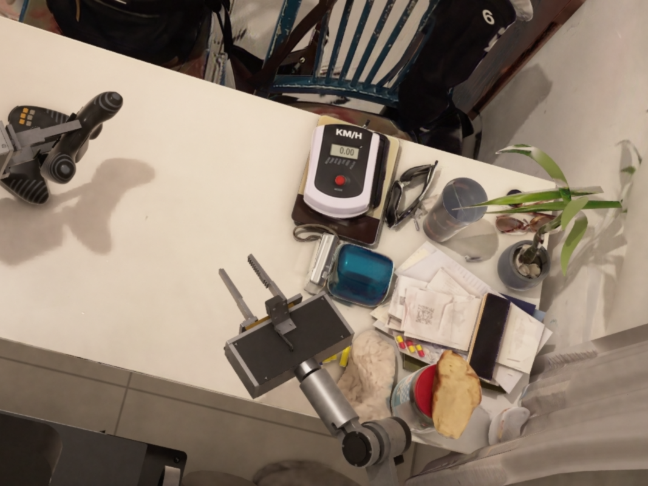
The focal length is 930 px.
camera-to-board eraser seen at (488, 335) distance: 1.49 m.
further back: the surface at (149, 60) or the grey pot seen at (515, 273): The surface at (149, 60).
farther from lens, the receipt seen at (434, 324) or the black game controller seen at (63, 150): The receipt.
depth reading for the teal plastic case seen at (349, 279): 1.49 m.
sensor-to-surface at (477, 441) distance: 1.51 m.
